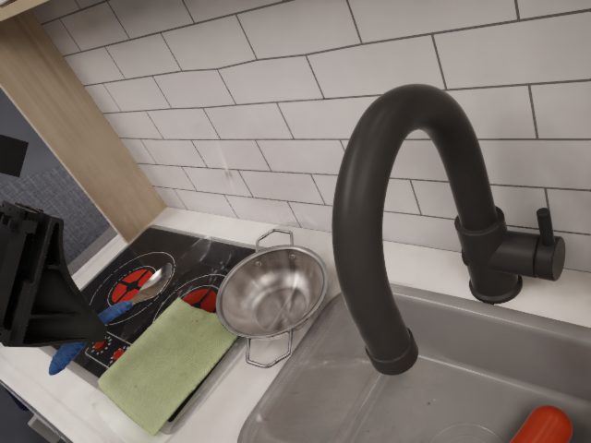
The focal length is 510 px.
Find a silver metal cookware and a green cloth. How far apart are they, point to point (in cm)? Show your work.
Silver metal cookware: at (276, 283), depth ≈ 46.6 cm
Green cloth: at (133, 388), depth ≈ 43.6 cm
Difference across the image ≈ 14.8 cm
Depth difference = 46.6 − 43.6 = 3.0 cm
Straight-line distance = √(difference across the image² + depth difference²) = √(14.8² + 3.0²) = 15.1 cm
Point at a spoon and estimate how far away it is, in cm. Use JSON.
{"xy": [152, 282], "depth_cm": 49.2}
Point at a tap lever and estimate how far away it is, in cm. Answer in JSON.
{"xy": [545, 268], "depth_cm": 31.9}
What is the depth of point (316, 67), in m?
0.370
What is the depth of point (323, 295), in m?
0.403
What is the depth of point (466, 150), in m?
0.297
